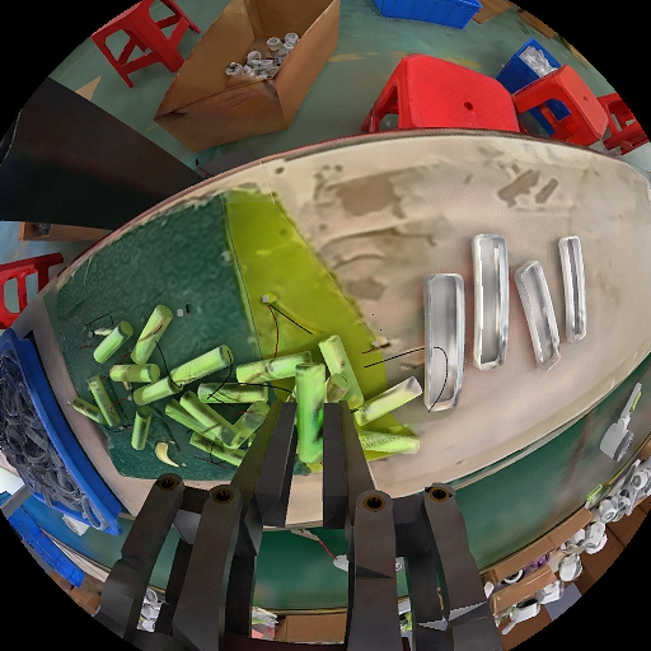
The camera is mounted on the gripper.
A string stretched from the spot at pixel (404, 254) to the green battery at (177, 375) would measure 18.4 centimetres.
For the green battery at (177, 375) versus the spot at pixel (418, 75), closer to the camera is the green battery at (177, 375).
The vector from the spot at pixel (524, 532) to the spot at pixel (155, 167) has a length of 102.5 centimetres.
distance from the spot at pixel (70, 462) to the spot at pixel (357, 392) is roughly 35.6 centimetres
